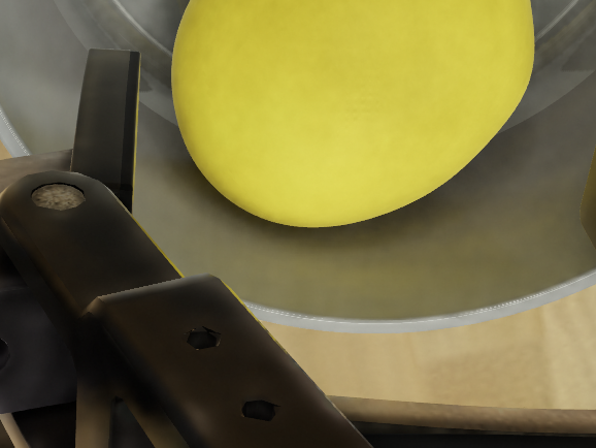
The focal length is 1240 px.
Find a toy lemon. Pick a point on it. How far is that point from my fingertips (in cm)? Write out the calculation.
Where the fingertips would meet: at (361, 116), depth ≈ 17.0 cm
Toy lemon: at (270, 71), depth ≈ 18.3 cm
Forward = object depth - fingertip depth = 18.3 - 17.0 = 1.3 cm
Right of the fingertips ≈ -1.1 cm
Down from the fingertips ≈ -0.7 cm
Straight-line distance = √(forward² + right² + down²) = √(1.3² + (-1.1)² + (-0.7)²) = 1.8 cm
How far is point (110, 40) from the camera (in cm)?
22.9
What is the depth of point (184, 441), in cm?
8.6
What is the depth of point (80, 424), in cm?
10.6
